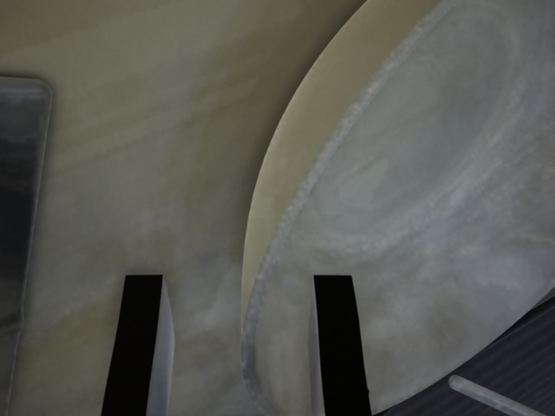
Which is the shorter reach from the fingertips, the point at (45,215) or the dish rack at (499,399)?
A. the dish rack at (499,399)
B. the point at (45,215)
B
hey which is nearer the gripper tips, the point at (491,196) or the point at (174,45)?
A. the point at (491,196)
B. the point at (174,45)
B
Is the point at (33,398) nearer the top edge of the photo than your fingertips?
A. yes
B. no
B
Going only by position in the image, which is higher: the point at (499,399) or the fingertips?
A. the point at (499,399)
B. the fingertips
B
